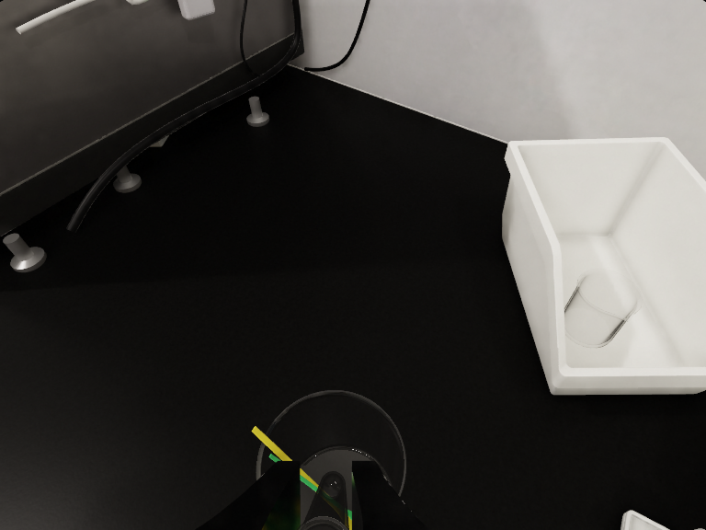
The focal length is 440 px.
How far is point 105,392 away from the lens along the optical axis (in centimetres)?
39.0

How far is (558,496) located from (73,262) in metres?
0.528

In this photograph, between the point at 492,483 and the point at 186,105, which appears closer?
the point at 492,483

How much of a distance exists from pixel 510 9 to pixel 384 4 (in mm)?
189

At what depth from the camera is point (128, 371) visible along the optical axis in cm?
40.4

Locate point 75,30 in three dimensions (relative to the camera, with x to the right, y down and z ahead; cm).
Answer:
(-28.9, -24.4, 46.0)

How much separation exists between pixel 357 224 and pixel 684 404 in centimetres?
35.4

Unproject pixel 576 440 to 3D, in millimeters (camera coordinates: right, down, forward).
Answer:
(177, 138, 348)

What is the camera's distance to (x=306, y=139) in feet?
2.154

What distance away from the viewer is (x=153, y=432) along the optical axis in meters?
0.365

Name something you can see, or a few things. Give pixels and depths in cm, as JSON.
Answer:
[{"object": "small clear glass beaker", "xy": [620, 297], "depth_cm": 39.1}]

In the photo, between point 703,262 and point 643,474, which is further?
point 703,262

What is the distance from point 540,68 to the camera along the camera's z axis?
0.541 meters

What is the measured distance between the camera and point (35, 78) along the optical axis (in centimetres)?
44.6

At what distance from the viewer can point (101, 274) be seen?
19.14 inches

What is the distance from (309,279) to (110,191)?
0.319 meters

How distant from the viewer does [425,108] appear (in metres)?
0.688

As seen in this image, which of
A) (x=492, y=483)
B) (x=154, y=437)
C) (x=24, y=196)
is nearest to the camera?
(x=492, y=483)
